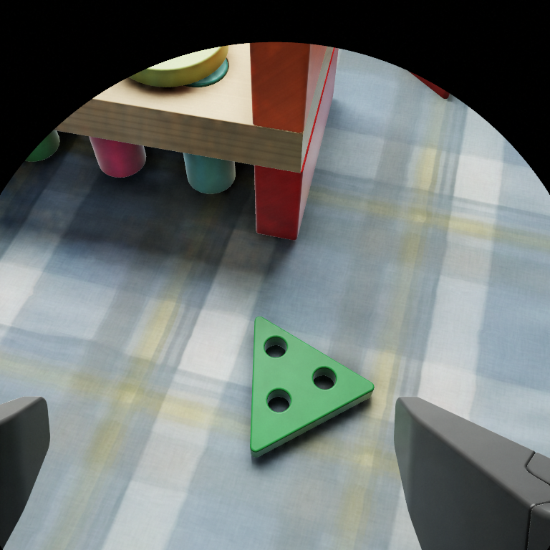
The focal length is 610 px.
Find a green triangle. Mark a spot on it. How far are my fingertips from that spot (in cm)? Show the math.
Where the fingertips would meet: at (222, 423), depth ≈ 12.0 cm
Green triangle: at (316, 402), depth ≈ 22.1 cm
Ahead = object depth − fingertip depth = 22.1 − 12.0 = 10.1 cm
Right of the fingertips ≈ 2.5 cm
Down from the fingertips ≈ 1.7 cm
Straight-line distance = √(ahead² + right² + down²) = √(10.1² + 2.5² + 1.7²) = 10.5 cm
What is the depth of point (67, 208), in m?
0.275
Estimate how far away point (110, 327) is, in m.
0.245
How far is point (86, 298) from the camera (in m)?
0.252
